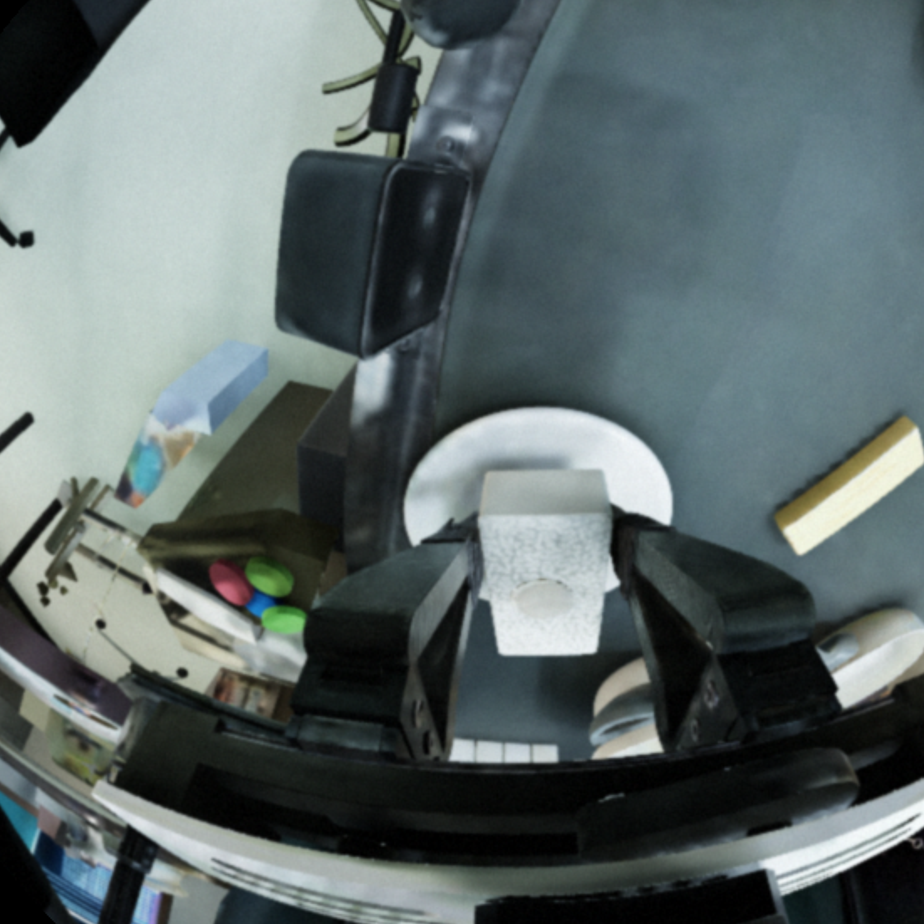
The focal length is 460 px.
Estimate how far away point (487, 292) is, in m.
0.13
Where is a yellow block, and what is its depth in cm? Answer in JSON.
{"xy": [876, 477], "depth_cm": 15.6}
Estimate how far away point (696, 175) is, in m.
0.11
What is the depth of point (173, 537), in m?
0.40
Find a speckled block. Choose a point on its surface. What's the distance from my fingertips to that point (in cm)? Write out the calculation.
Where the fingertips would meet: at (543, 517), depth ≈ 14.9 cm
Speckled block: at (557, 555), depth ≈ 12.9 cm
Ahead = object depth - fingertip depth = 12.9 - 14.9 = -2.0 cm
Right of the fingertips ≈ 0.3 cm
Down from the fingertips ≈ 0.8 cm
Distance = √(ahead² + right² + down²) = √((-2.0)² + 0.3² + 0.8²) = 2.2 cm
